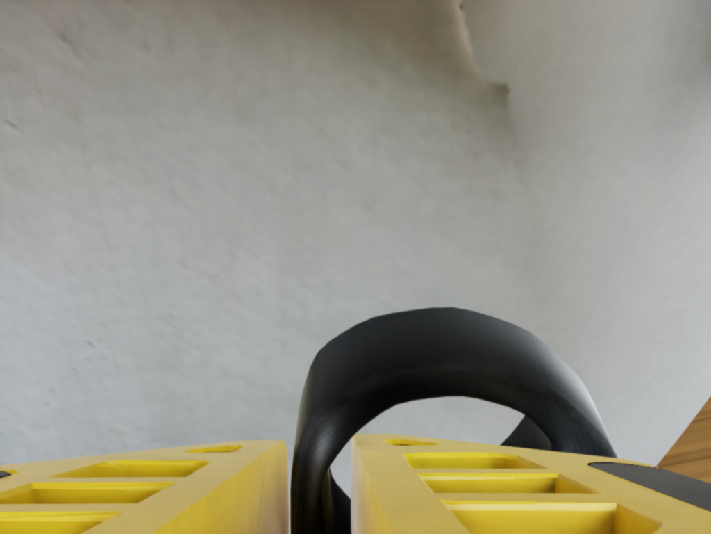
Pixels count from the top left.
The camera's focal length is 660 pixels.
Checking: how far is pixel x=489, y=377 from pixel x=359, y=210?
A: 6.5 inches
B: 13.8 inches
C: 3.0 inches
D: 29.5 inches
C
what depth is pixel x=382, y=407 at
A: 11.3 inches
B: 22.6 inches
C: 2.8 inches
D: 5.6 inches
C
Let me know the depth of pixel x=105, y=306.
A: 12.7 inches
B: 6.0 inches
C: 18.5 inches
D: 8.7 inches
B
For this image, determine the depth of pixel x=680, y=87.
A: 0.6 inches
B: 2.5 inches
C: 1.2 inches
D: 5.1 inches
D
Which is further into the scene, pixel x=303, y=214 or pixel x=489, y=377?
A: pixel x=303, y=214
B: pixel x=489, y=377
A
